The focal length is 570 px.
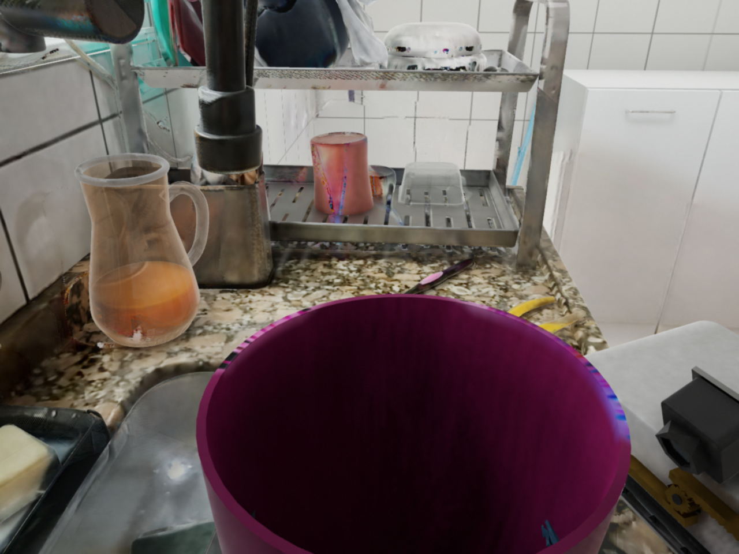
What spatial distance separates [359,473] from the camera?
19.0cm

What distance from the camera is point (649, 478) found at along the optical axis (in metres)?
0.221

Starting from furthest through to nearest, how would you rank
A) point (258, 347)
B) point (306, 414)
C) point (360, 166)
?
point (360, 166), point (306, 414), point (258, 347)

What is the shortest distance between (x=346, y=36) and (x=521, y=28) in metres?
0.283

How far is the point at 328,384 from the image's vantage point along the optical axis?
0.174m

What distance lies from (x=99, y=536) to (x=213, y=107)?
0.357 m

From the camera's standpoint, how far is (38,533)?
0.364m

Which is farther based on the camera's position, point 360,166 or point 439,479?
point 360,166

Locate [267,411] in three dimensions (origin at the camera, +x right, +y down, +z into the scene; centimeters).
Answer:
(-2.9, 3.8, 15.9)

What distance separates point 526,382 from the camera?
0.520ft

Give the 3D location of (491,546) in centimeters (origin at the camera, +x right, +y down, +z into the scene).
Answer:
(3.8, 8.5, 17.8)

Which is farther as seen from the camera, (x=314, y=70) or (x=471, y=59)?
(x=471, y=59)

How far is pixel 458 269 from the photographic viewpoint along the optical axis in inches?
28.04

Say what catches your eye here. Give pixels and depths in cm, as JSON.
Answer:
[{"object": "salmon-pink cup", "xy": [353, 183], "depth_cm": 81.6}, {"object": "black sink faucet", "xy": [236, 150], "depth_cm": 40.8}, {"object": "steel dish drying rack", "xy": [522, 82], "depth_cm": 63.8}, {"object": "orange juice jug", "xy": [149, 266], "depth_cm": 52.7}, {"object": "clear food tub", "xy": [437, 180], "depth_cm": 85.3}]

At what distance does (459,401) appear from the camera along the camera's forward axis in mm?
177

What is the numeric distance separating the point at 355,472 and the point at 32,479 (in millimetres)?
307

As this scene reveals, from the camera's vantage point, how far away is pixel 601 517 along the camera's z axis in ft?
0.322

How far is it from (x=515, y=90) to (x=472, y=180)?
0.286m
